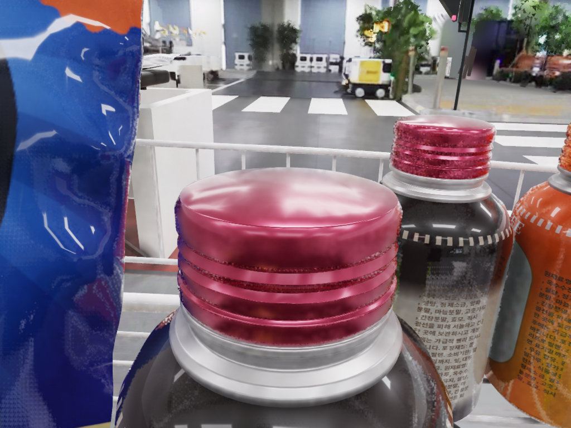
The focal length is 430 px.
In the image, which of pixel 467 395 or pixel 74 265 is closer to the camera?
pixel 74 265

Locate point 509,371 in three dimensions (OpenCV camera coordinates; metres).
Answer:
(0.101, 0.071, 0.194)

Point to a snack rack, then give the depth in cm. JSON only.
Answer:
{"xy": [324, 152], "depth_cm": 24.2}

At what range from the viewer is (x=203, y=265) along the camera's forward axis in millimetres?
62

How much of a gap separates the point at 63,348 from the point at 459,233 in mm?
135

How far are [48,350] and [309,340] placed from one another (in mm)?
98

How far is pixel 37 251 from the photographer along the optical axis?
0.385 ft

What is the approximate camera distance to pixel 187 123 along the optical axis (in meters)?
1.89

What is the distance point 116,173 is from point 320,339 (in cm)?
9.2

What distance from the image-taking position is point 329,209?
2.40 inches

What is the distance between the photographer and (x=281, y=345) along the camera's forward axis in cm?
6.1

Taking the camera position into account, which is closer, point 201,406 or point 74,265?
point 201,406

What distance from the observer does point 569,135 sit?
0.570ft

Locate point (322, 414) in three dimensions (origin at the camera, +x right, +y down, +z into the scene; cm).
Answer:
(0.5, 2.9, 6.2)

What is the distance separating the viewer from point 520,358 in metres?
0.19

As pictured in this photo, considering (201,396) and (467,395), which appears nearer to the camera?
(201,396)

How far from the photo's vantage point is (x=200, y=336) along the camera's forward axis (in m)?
0.07

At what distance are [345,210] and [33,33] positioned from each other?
0.348 feet
